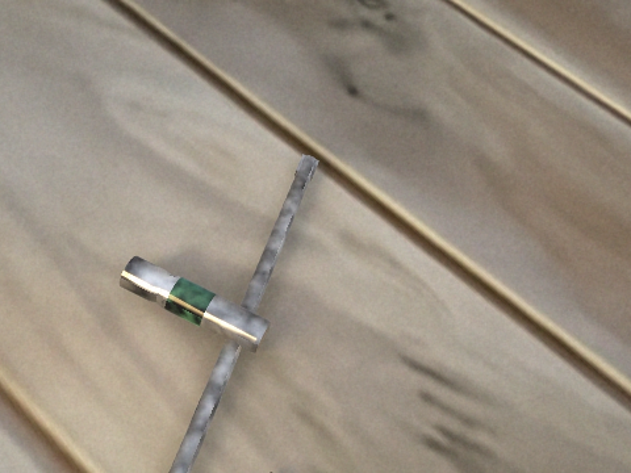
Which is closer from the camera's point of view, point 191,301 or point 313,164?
point 191,301

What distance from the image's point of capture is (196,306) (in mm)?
293

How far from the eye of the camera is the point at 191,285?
0.298m

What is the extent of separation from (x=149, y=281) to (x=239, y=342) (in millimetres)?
45

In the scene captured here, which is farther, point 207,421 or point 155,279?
point 155,279

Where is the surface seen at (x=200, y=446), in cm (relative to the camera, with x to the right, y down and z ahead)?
(-4.3, 7.9, 26.9)

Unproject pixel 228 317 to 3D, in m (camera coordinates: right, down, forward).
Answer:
(-0.036, 0.033, 0.293)

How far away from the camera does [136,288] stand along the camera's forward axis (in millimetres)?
297

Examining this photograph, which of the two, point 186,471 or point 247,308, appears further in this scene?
point 247,308

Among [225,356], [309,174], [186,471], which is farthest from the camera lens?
[309,174]

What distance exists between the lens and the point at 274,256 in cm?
32.4

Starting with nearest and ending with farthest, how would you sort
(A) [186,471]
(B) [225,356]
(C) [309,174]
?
(A) [186,471] < (B) [225,356] < (C) [309,174]

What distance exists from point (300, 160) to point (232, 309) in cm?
10.0

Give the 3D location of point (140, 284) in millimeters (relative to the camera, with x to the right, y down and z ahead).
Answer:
(-73, 20, 296)

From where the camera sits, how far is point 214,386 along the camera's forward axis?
282 mm

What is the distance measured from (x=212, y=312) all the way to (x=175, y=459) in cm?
6.0

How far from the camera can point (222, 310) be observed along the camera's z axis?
294 mm

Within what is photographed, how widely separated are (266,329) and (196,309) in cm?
3.0

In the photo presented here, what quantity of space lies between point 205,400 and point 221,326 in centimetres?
3.1

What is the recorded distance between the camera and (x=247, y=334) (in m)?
0.292

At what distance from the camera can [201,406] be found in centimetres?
27.6

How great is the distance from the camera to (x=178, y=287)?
0.969ft
